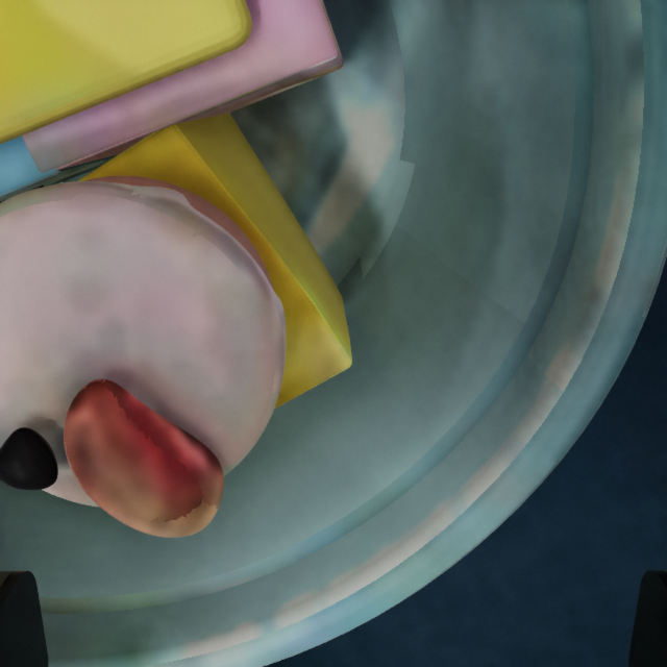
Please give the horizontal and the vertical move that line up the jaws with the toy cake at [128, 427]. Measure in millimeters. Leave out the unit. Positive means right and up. -37, 15
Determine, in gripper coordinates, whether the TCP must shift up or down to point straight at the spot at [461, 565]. down
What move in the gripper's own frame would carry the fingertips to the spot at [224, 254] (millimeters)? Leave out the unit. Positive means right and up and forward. -21, 43, 40
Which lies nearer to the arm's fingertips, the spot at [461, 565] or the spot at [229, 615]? spot at [229, 615]
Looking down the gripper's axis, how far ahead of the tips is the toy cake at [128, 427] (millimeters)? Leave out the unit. 27
